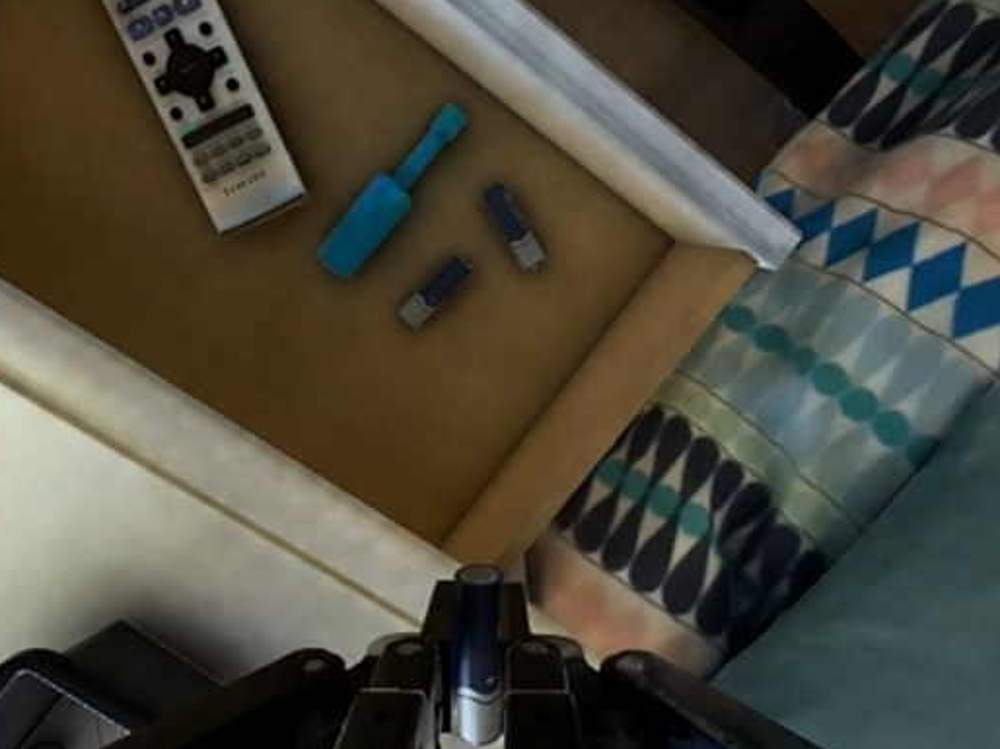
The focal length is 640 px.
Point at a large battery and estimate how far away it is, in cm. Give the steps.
Pixel: (499, 197)
Opposite edges: (490, 186), (536, 268)
Span in the image = sqrt((536 - 490)^2 + (268 - 186)^2) = 94 px
True span ≈ 5.0 cm
Distance = focal length * true span / span in the image = 640 * 5.0 / 94 = 34.0 cm
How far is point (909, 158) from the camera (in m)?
0.350
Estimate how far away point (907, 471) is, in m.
0.311
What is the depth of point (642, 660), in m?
0.127
